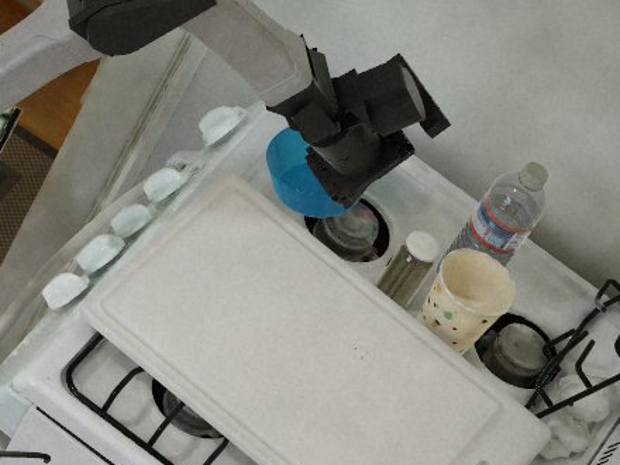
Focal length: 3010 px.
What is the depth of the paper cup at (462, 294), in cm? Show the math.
Actual span ≈ 7.8 cm
Opposite edges: (437, 274), (495, 321)
Span in pixels = √((495 - 437)² + (321 - 274)²) = 75 px
Depth = focal length · actual span / span in pixels = 3010 · 7.8 / 75 = 313.0 cm
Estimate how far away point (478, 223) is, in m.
3.218
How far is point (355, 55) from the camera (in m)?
3.398
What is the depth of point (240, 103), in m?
3.523
